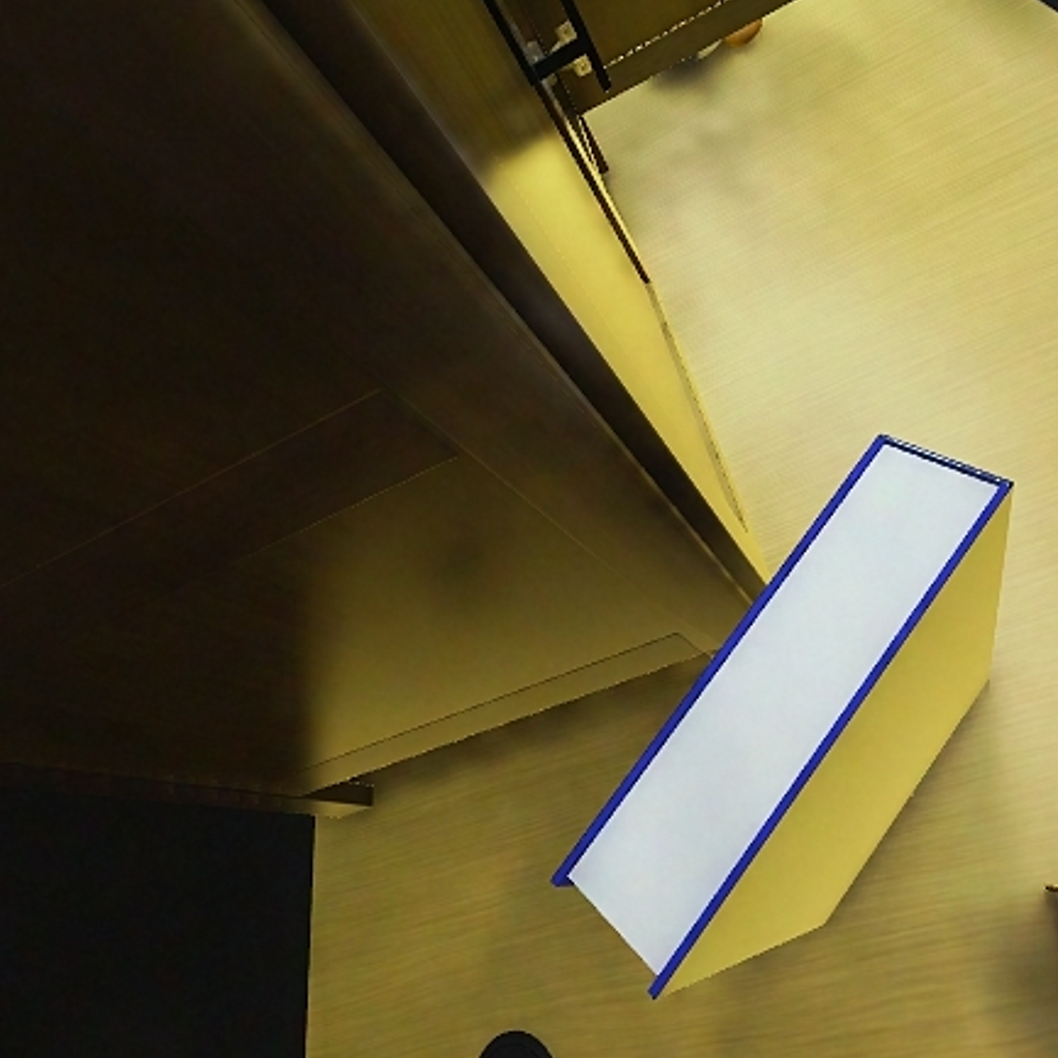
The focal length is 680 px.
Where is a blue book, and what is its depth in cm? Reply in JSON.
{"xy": [758, 739], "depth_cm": 18.2}
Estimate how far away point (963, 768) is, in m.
0.362
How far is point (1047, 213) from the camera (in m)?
0.498
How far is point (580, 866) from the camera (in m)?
0.186
